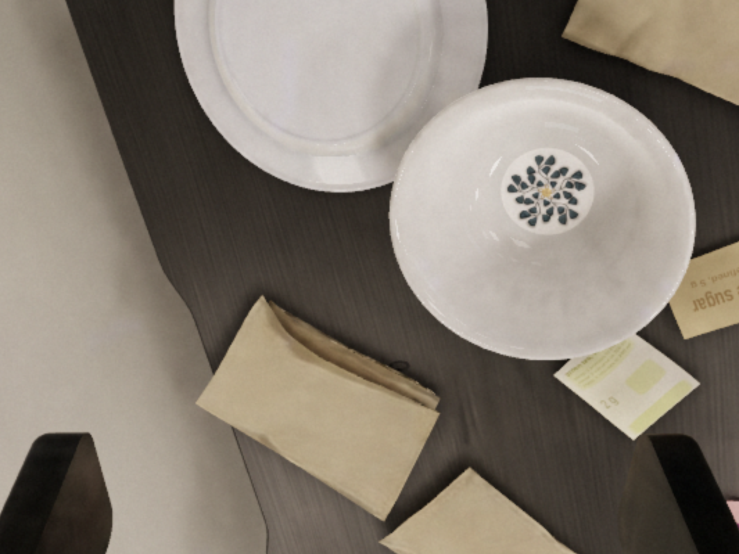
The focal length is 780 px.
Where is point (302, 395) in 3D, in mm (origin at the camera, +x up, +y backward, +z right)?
(-81, -533, -46)

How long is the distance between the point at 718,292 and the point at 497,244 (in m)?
0.122

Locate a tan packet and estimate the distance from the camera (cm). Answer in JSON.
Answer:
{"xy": [724, 292], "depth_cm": 42.9}

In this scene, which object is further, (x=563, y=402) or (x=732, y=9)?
(x=563, y=402)

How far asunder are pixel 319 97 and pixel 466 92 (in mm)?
84

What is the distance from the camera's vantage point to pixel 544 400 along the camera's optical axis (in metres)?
0.500

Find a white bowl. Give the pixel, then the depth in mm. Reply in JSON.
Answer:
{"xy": [502, 243], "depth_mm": 453}

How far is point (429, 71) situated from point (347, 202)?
10.0 cm

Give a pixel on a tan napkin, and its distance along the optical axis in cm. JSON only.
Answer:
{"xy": [491, 536], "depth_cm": 54.9}

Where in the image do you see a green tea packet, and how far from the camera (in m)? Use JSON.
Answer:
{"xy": [634, 403], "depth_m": 0.474}

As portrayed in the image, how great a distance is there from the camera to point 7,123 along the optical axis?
0.571 m

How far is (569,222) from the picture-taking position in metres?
0.440

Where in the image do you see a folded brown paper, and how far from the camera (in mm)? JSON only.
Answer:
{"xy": [375, 443], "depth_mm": 539}

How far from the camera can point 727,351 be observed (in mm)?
449

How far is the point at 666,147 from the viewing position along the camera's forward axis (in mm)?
350

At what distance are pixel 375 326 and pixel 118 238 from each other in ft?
0.906

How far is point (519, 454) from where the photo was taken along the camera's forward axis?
1.714ft

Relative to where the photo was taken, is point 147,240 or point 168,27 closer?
point 168,27

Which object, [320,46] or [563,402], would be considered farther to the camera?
[563,402]

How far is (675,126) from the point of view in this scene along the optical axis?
1.342 feet

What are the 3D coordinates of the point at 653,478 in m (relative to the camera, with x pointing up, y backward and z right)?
(-0.027, -0.106, 0.038)

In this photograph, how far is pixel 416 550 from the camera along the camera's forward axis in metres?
0.575
